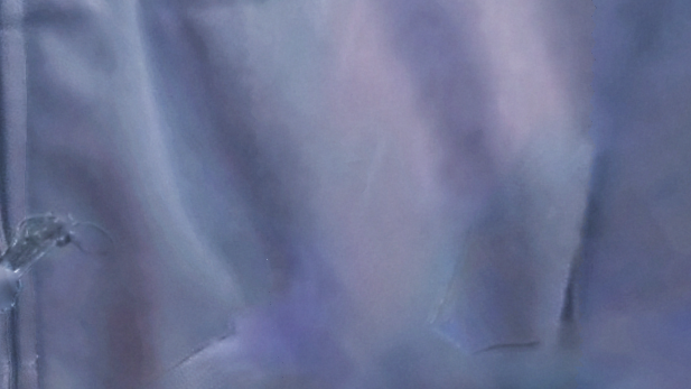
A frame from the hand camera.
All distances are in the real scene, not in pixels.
Question: What's the length of the vector from point <550, 224> to point <344, 185>? Roughly is fine. Reply in plain English.
Answer: My estimate is 6 cm.

Question: Looking at this photo, what's the depth of point <474, 76>? Roughly is fine. Reply in plain English.
Answer: It's roughly 22 cm from the lens.

Question: What's the z-distance of point <50, 185> from the camera? Roughly is fine. Reply in plain English.
Answer: I'd say 23 cm.

Question: i need the depth for point <580, 141>
Roughly is fine. Reply in plain English.
Answer: It's about 23 cm away.

Question: If I'm looking through this camera, how far away is point <344, 185>? Roughly is fine. Reply in plain English.
Answer: About 23 cm.

Question: What depth would a depth sensor at the camera report for point <445, 71>? Roughly is fine. Reply in plain English.
Answer: That's 23 cm.

Question: Along the viewing direction, how far away is point <550, 224>? Roughly is fine. Reply in plain English.
Answer: It's 24 cm away.

